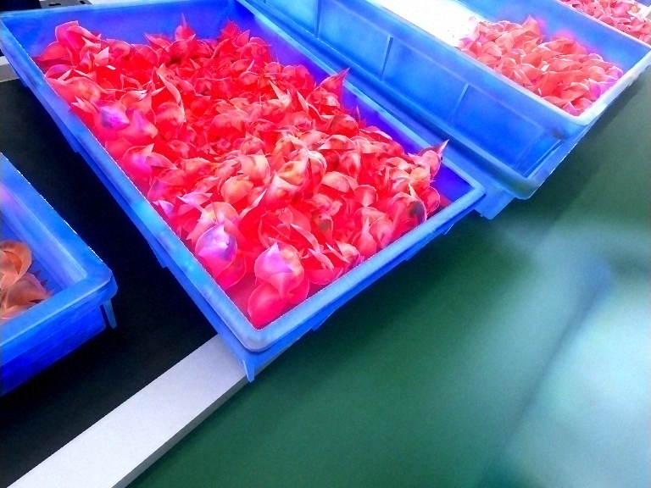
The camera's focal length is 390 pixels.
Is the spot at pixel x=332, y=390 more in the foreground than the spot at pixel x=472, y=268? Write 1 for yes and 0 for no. 1
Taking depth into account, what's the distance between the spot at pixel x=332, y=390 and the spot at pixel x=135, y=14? Best guess: 465 millimetres.
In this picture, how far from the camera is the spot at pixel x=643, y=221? 577 millimetres.
